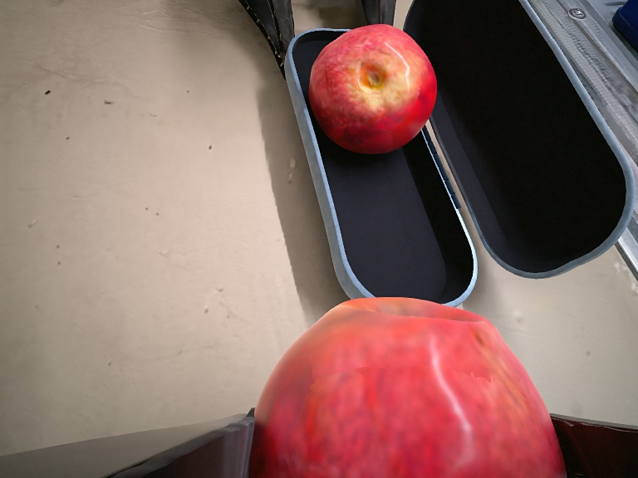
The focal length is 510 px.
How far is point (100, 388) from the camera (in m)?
0.185
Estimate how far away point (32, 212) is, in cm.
22.0
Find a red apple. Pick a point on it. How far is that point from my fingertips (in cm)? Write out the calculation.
Where the fingertips would meet: at (394, 449), depth ~ 10.1 cm
Red apple: at (366, 82), depth ~ 20.9 cm
Forward = object depth - fingertip depth = 20.9 - 10.1 = 10.8 cm
Right of the fingertips ~ 0.5 cm
Down from the fingertips ~ -10.6 cm
Straight-line distance = sqrt(forward**2 + right**2 + down**2) = sqrt(10.8**2 + 0.5**2 + (-10.6)**2) = 15.1 cm
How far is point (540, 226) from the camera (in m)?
0.201
